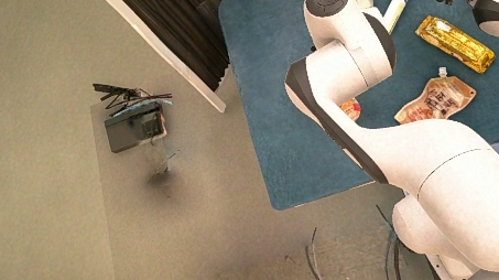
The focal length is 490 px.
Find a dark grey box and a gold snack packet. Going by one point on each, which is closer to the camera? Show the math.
Dark grey box: pixel (123, 126), depth ≈ 237.2 cm
Gold snack packet: pixel (458, 49), depth ≈ 126.1 cm
Comparison: 126.1 < 237.2
Closer to the camera: gold snack packet
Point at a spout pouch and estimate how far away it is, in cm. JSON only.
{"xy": [453, 93], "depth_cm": 125.8}
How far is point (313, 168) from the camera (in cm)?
132.8
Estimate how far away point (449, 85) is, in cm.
126.7
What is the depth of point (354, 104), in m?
1.295
